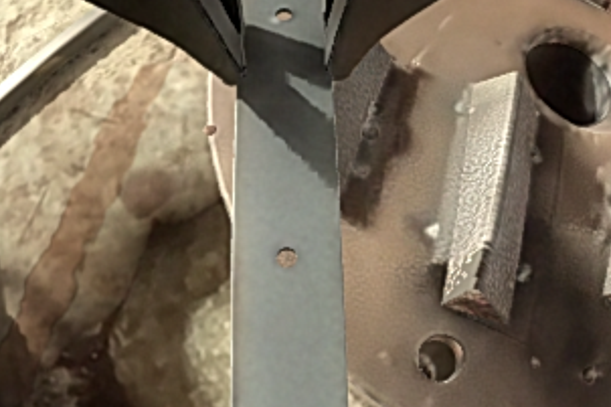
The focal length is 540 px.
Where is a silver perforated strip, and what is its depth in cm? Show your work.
Pixel: (294, 205)
Edge pixels: (230, 297), (343, 294)
Apparent span = √((343 - 230)² + (297 - 294)²) = 113 px
Real span ≈ 2.2 cm
Depth = focal length × real span / apparent span = 540 × 2.2 / 113 = 10.5 cm
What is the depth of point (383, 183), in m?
0.199
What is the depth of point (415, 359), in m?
0.182
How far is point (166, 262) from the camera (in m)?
0.276
